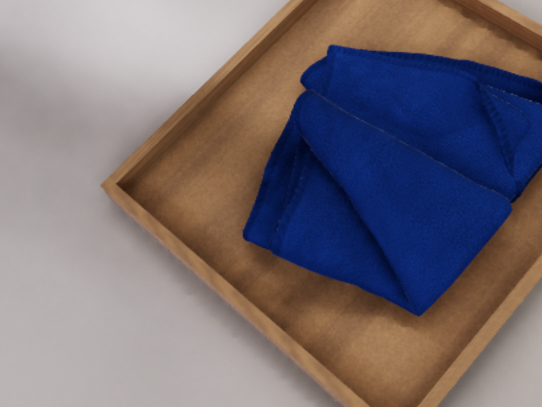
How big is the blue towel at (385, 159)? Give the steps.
True size: about 14.9 cm
Opposite edges: (288, 118), (510, 212)
Size in the image = sqrt((510 - 288)^2 + (212 - 118)^2) = 241 px
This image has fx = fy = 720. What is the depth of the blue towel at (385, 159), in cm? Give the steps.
Distance from the camera = focal length * true size / size in the image = 720 * 14.9 / 241 = 44.5 cm
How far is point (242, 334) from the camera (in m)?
0.472
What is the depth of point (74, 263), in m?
0.509
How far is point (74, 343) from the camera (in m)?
0.485
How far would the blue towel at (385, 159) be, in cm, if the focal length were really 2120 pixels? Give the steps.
Distance from the camera = focal length * true size / size in the image = 2120 * 14.9 / 241 = 131.1 cm
